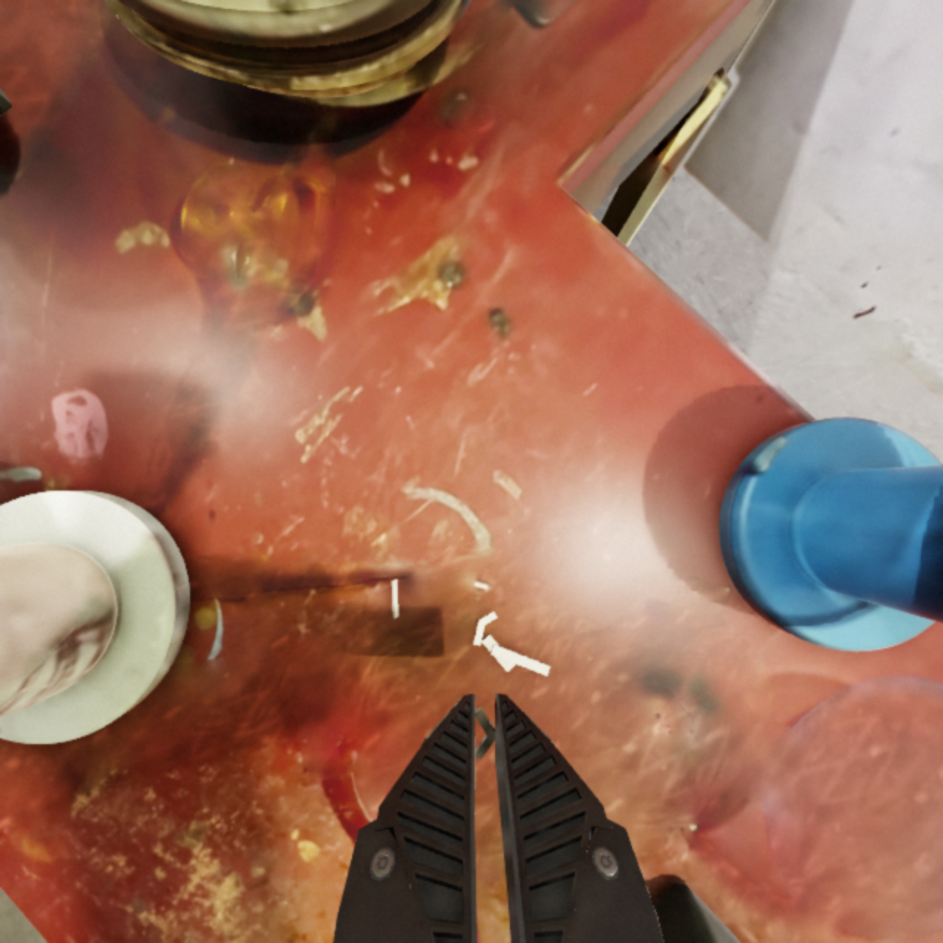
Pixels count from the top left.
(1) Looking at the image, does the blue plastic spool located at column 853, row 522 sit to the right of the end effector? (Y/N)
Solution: Y
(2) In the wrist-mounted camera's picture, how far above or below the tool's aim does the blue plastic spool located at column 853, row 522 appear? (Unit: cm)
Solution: up by 7.3
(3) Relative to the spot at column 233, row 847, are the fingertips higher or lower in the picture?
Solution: higher
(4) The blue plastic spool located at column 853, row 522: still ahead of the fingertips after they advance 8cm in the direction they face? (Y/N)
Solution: N
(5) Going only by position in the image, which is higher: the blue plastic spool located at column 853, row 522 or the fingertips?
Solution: the blue plastic spool located at column 853, row 522
